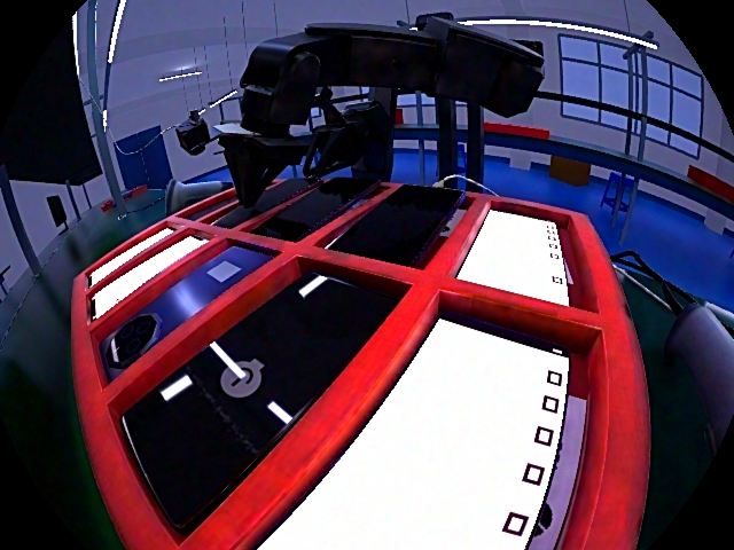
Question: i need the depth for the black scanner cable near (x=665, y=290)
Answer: 123 mm

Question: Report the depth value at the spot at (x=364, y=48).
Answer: 223 mm

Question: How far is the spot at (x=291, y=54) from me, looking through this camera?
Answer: 188 mm

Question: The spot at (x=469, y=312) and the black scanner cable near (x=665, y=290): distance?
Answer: 189 mm

